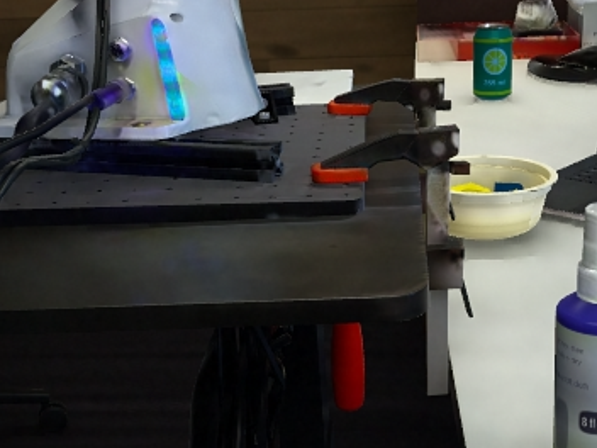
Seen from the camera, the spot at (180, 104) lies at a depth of 77 centimeters.
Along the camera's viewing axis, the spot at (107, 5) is 76 centimeters out.
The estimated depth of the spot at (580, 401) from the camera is 55 centimeters.
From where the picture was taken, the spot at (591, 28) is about 208 centimeters away.
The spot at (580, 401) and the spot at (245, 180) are 30 centimeters apart.
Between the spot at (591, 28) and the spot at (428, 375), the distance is 148 centimeters.
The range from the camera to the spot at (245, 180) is 74 centimeters.
